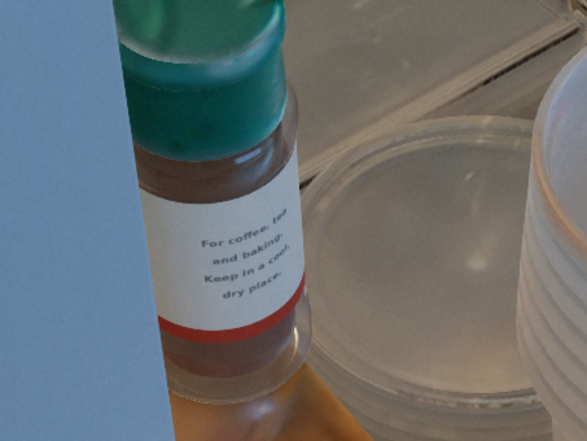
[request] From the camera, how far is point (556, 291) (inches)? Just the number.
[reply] 26.0
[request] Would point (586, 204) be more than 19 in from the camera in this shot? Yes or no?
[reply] yes
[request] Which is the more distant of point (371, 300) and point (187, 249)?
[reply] point (371, 300)
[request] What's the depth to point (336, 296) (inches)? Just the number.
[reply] 32.0
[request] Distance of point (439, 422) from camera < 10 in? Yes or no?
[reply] no
